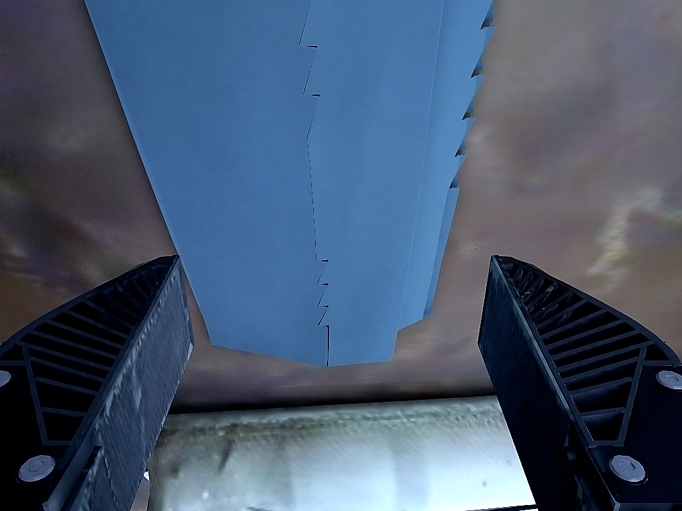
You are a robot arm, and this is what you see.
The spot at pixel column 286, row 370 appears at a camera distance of 456 mm.
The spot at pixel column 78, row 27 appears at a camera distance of 224 mm.
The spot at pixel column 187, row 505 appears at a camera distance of 424 mm.
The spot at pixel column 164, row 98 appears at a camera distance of 240 mm.
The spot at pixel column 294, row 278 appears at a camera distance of 321 mm.
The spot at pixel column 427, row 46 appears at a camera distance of 216 mm.
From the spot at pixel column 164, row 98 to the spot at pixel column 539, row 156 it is 192 mm.
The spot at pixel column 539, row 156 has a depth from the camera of 310 mm.
